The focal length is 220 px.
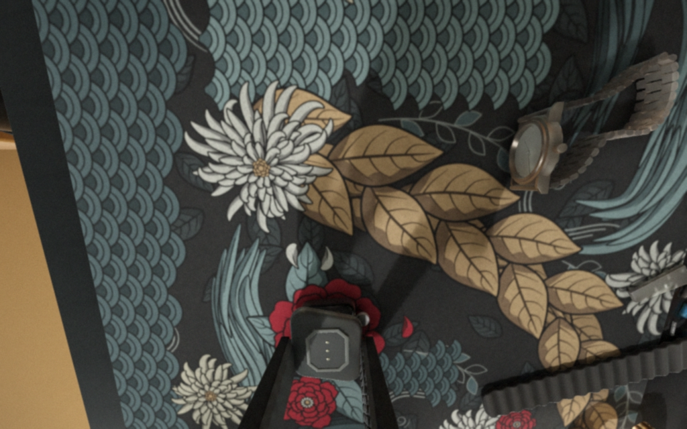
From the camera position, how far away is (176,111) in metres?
0.113

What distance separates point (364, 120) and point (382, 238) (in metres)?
0.065

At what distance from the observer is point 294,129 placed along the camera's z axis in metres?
0.115

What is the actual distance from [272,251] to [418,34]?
135mm

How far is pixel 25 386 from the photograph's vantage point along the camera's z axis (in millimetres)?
1030

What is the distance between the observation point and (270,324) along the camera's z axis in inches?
5.33

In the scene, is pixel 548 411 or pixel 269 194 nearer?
pixel 269 194

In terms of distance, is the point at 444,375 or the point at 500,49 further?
the point at 444,375

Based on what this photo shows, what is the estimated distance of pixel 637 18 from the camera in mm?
105

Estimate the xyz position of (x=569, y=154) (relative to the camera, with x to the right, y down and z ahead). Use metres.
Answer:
(0.111, -0.030, 0.108)

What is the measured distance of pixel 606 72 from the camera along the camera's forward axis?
0.109 m

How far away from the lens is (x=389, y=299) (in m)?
0.132

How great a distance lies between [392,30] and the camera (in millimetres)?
106

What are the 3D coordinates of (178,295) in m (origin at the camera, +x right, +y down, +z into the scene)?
(-0.099, 0.049, 0.132)

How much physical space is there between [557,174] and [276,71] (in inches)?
5.69

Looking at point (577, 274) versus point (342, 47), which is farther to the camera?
point (577, 274)

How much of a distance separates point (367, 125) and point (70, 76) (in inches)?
5.98
